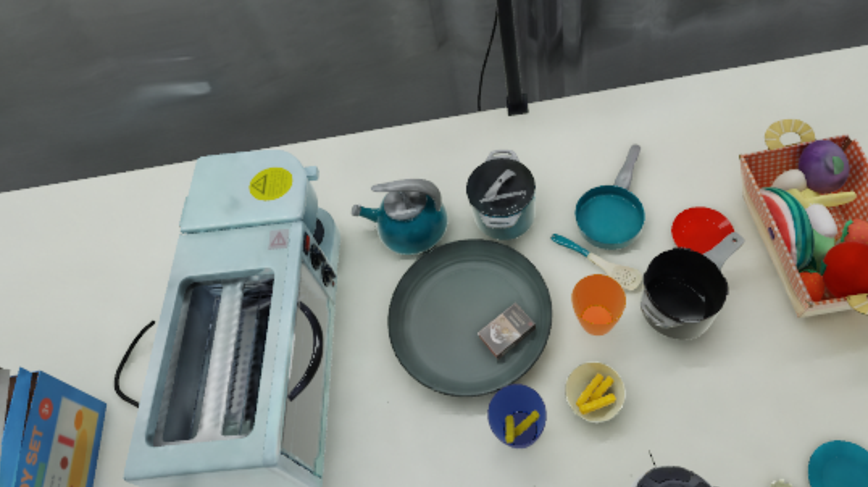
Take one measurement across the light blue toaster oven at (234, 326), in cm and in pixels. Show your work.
Physical span ~ 23.7 cm
Opposite edges: (158, 321), (332, 334)
Apparent span = sqrt((332 - 158)**2 + (334 - 321)**2) = 174 px
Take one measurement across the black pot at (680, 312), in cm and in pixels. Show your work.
Physical span ~ 11.9 cm
Opposite edges: (647, 268), (729, 293)
Apparent span = sqrt((729 - 647)**2 + (293 - 268)**2) = 86 px
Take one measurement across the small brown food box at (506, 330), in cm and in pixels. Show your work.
Physical span ~ 7.6 cm
Opposite edges: (487, 347), (526, 314)
Apparent span = sqrt((526 - 487)**2 + (347 - 314)**2) = 51 px
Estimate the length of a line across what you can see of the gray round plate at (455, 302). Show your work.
Physical span ~ 25.1 cm
Opposite edges: (387, 317), (551, 317)
Apparent span = 551 - 387 = 164 px
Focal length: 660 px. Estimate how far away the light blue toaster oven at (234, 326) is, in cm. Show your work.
Depth = focal length * physical span / apparent span = 660 * 23.7 / 174 = 89.9 cm
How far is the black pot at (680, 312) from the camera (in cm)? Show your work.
Depth = focal length * physical span / apparent span = 660 * 11.9 / 86 = 91.3 cm
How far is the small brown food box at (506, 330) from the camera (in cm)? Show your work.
Depth = focal length * physical span / apparent span = 660 * 7.6 / 51 = 98.4 cm
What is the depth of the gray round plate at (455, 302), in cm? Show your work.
Depth = focal length * physical span / apparent span = 660 * 25.1 / 164 = 101.0 cm
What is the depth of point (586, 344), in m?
0.995
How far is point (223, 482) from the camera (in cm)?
80.0
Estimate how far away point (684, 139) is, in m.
1.197
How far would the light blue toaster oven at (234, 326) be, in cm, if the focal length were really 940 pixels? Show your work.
Depth = focal length * physical span / apparent span = 940 * 23.7 / 174 = 128.0 cm
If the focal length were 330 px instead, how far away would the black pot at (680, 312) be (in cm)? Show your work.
Depth = focal length * physical span / apparent span = 330 * 11.9 / 86 = 45.7 cm
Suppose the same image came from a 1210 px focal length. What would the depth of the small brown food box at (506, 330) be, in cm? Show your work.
Depth = focal length * physical span / apparent span = 1210 * 7.6 / 51 = 180.3 cm
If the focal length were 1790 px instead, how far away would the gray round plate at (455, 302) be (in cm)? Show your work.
Depth = focal length * physical span / apparent span = 1790 * 25.1 / 164 = 274.0 cm
